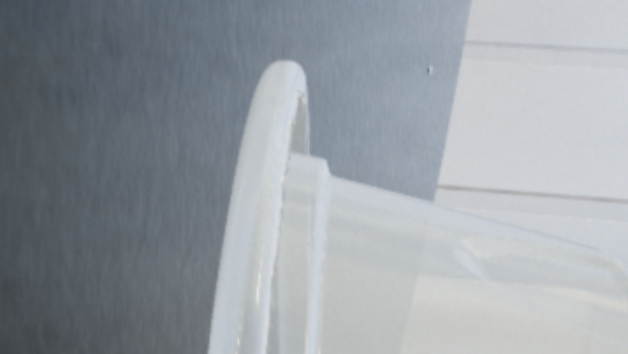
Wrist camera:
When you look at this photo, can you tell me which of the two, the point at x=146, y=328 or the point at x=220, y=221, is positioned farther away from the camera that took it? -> The point at x=220, y=221.
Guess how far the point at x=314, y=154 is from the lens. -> 31.5 cm.
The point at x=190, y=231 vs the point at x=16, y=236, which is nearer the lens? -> The point at x=16, y=236.
